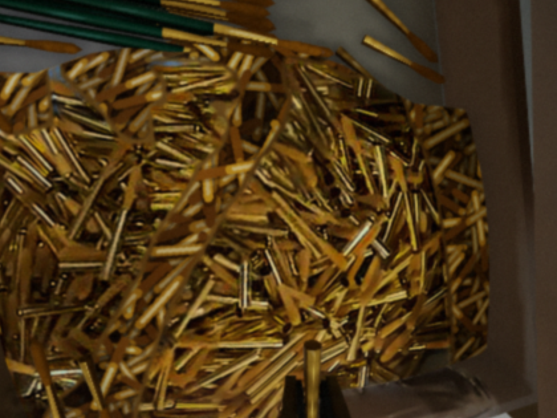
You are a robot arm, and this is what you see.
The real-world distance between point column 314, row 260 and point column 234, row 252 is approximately 46 millimetres.
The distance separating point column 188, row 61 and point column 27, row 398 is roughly 222 millimetres.
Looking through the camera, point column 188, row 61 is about 198 millimetres away.
